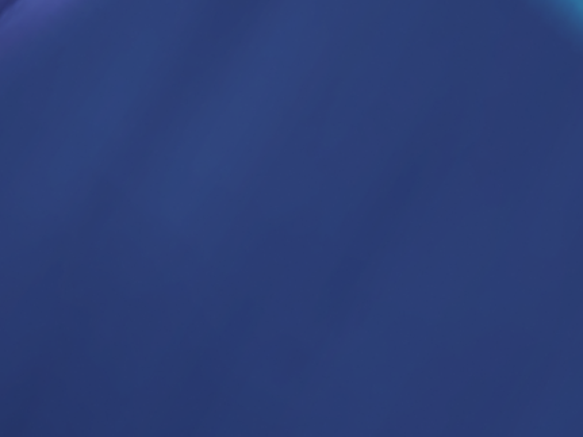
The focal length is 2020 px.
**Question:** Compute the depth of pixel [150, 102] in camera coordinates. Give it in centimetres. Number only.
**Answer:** 37

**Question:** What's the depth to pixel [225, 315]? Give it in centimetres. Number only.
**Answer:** 35

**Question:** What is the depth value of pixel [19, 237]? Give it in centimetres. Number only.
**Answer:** 36

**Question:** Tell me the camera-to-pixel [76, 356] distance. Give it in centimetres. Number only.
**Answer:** 35

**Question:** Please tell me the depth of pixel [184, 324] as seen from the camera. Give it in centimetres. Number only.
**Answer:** 35

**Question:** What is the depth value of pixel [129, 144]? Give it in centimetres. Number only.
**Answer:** 36

